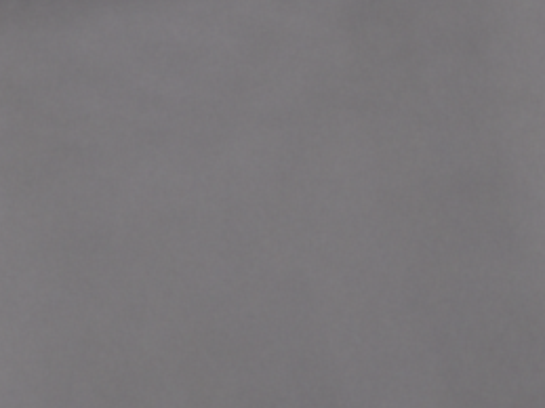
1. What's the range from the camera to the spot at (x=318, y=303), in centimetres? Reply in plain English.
It's about 21.0 cm away.
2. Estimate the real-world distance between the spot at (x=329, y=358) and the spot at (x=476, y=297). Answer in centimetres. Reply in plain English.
I'd say 3.0 cm.
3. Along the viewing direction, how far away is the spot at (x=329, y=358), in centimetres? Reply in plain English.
Estimated at 21.0 cm.
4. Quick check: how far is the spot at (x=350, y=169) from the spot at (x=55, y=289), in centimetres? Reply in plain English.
Looks like 5.6 cm.
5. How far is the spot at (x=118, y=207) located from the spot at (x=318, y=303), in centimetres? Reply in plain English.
Around 3.9 cm.
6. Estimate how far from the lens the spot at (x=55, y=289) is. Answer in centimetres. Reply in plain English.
That's 20.0 cm.
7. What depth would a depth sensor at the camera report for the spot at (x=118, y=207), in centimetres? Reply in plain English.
About 20.3 cm from the camera.
